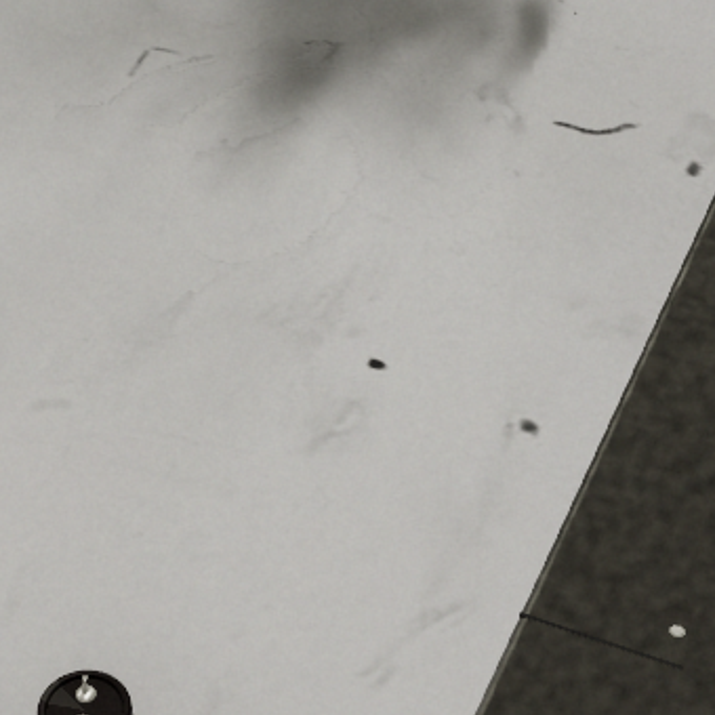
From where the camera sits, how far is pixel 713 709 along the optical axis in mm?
729

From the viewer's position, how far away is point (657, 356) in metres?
0.811

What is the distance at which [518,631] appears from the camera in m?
0.747

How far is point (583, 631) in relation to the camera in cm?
74.6

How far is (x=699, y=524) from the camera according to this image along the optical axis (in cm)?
76.9

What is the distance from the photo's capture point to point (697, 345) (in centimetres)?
81.4

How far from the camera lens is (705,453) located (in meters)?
0.786

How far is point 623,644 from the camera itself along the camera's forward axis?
2.438 feet
